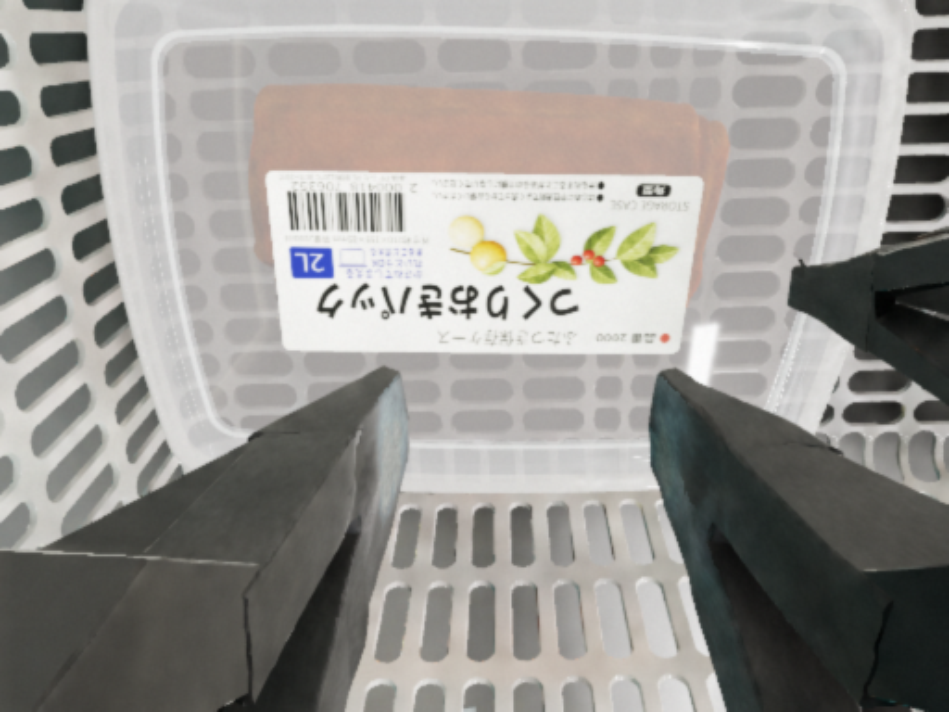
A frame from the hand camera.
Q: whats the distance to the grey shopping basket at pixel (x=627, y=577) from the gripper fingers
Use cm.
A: 20.4
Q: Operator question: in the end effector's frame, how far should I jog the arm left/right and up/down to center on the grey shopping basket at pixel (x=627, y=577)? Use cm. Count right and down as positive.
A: 4.9, 13.6
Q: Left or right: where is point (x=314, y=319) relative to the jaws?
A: left
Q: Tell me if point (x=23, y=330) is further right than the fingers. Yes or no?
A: no
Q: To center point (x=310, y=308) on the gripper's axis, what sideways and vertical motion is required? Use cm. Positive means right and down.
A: -5.3, 2.3
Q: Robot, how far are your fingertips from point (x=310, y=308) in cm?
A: 12.9
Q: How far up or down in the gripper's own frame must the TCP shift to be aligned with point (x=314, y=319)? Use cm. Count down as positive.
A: 2.6
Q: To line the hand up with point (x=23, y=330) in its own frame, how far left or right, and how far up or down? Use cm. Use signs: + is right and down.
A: -19.0, 6.6
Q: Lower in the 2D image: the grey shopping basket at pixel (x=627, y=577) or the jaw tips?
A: the grey shopping basket at pixel (x=627, y=577)
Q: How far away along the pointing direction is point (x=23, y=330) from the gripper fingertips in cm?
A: 21.1
